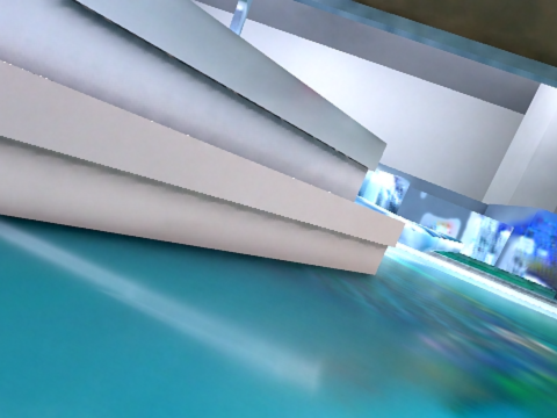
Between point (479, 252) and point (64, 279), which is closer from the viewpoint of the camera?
point (64, 279)

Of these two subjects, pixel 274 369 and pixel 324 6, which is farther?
pixel 324 6

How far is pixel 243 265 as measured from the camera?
0.068m

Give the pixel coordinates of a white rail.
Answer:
[453,269]

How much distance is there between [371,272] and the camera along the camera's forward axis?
10.4 centimetres

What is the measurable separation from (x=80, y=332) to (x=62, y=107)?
0.131ft

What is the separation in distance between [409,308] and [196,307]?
0.074 meters

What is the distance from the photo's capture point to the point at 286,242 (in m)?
0.079

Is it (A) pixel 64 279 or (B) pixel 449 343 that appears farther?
(B) pixel 449 343

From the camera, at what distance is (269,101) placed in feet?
0.220

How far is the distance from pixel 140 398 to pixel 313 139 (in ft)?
0.242

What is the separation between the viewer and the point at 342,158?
0.088 metres

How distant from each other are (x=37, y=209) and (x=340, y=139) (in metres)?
0.080

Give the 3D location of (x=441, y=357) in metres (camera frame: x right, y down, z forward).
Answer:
(0.042, 0.037, 0.057)

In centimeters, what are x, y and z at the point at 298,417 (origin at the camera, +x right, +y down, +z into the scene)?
(0.3, 2.6, 3.0)

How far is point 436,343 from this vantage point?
6.3 cm

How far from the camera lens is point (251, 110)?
68 millimetres

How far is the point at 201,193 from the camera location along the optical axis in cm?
6.4
